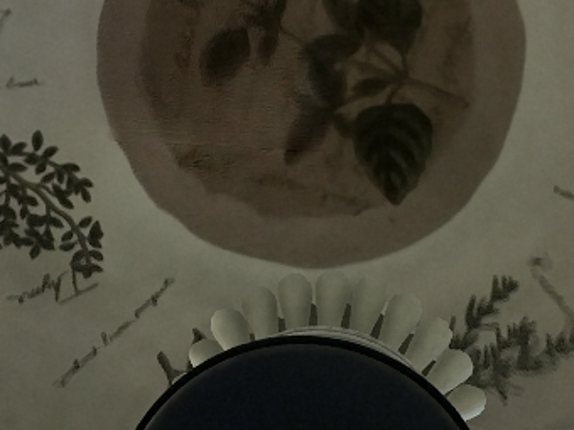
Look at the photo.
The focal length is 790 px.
What's the camera depth reading for the spot at pixel x=417, y=71? 28.1 cm.
How far from the camera would you say the spot at pixel x=279, y=144 is? 28.5 cm.
Roughly how far is the spot at pixel x=279, y=144 from the spot at pixel x=194, y=279 in the actual scene? 5.7 cm.
Checking: how far is the spot at pixel x=10, y=154 from the spot at pixel x=417, y=71? 14.6 cm.
Looking at this photo, what's the depth of the spot at pixel x=174, y=353? 27.5 cm.
